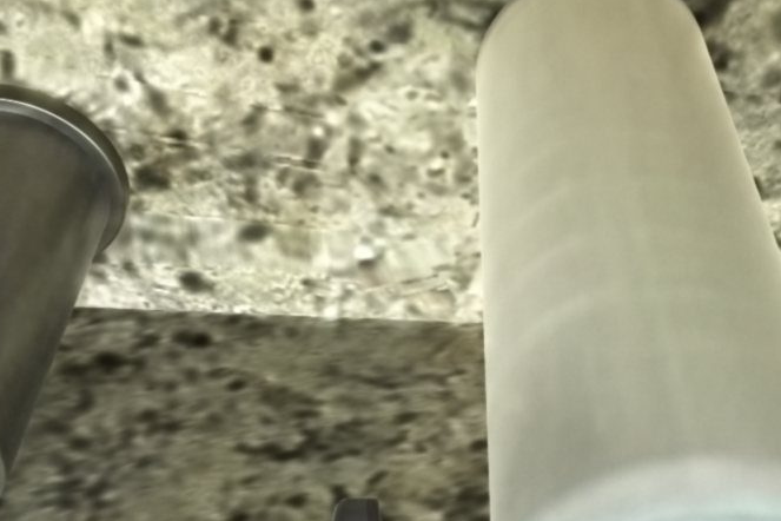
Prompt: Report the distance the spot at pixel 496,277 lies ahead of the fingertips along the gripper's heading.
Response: About 4.6cm

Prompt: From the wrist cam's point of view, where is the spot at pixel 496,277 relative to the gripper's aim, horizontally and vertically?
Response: 2.4cm left; 2.9cm up

